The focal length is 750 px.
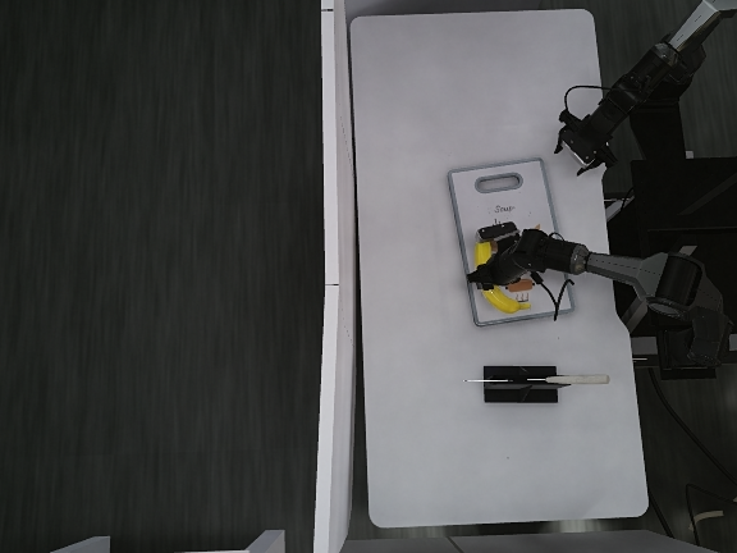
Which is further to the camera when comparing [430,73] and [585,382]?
[430,73]

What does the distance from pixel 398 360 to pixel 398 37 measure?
77.9 centimetres

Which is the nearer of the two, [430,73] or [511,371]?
[511,371]

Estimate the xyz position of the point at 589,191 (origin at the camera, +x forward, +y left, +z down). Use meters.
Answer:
(1.722, -0.509, -0.196)

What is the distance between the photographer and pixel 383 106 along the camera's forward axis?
1.763m

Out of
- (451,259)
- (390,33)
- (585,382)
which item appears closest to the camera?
(585,382)

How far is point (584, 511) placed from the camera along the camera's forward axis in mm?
1569

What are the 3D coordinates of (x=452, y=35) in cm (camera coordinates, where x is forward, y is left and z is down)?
(180.5, -20.3, -58.4)

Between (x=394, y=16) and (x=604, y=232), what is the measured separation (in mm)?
722

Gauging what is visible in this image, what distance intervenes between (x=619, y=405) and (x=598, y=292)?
0.250 metres

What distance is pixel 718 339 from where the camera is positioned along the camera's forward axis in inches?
55.30

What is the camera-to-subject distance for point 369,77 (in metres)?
1.779

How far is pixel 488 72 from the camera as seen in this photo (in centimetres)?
178.5

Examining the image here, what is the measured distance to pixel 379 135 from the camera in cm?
174.8

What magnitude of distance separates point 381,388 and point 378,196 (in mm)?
438

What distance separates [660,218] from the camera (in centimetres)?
171.0

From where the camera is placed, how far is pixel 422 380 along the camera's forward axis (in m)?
1.625
